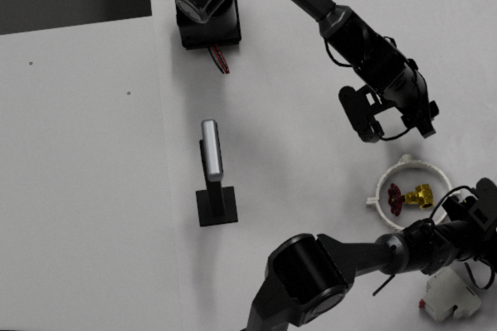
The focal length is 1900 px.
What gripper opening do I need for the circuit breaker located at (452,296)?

0.07m.

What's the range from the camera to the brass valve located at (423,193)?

2.93m.

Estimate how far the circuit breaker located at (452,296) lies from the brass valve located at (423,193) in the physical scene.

0.17m.

